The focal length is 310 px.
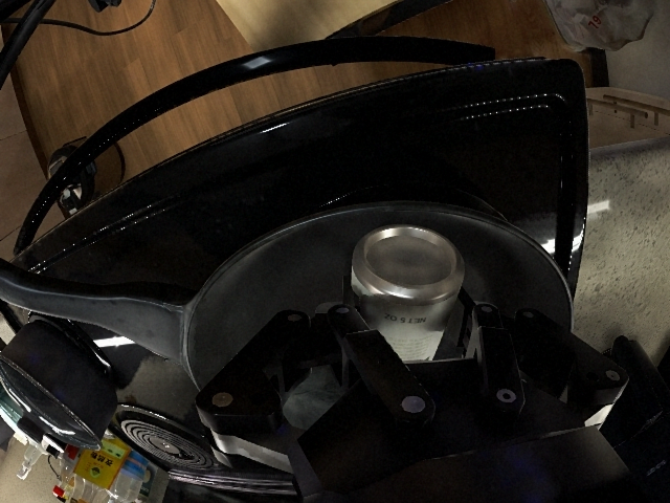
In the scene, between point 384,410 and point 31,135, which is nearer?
point 384,410

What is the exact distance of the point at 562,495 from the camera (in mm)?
23

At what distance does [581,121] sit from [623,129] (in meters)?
0.425

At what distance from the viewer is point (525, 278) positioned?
17.9 centimetres

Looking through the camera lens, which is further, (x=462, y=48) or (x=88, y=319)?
(x=462, y=48)

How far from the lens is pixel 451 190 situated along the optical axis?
0.181 metres

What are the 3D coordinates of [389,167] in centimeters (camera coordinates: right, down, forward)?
(3.3, -5.1, 18.1)

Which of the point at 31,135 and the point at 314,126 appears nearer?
the point at 314,126

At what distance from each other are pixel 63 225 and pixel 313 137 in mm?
235

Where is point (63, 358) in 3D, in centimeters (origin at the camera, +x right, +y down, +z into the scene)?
(-31.9, 12.6, 24.9)

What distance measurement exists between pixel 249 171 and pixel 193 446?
1.469 ft

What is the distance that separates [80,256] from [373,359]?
292mm

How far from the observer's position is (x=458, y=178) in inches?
7.17

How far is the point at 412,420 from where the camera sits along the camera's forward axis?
0.062 metres

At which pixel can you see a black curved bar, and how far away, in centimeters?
(214, 83), 21.3 centimeters

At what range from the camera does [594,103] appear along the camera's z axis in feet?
1.387

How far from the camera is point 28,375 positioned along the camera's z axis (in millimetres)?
199

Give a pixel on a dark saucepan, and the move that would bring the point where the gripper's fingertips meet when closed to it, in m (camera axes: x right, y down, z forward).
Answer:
[90, 406], offset (-0.328, 0.163, 0.089)

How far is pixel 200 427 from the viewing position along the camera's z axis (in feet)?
1.205
